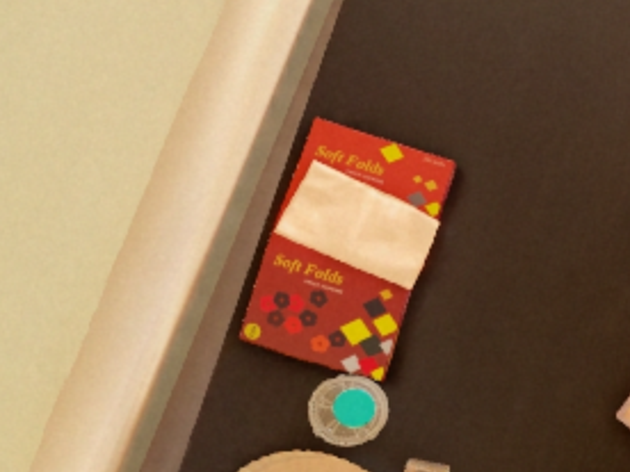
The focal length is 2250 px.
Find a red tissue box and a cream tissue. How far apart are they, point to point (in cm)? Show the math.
Red tissue box: at (281, 311), depth ≈ 201.7 cm
Cream tissue: at (368, 220), depth ≈ 203.2 cm
Difference in the image plane ≈ 11.2 cm
Depth difference = 203.2 - 201.7 = 1.5 cm
Distance = √(difference in the image plane² + depth difference²) = √(11.2² + 1.5²) = 11.3 cm
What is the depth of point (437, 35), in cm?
208.6
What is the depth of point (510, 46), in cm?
209.1
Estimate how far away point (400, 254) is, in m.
2.034
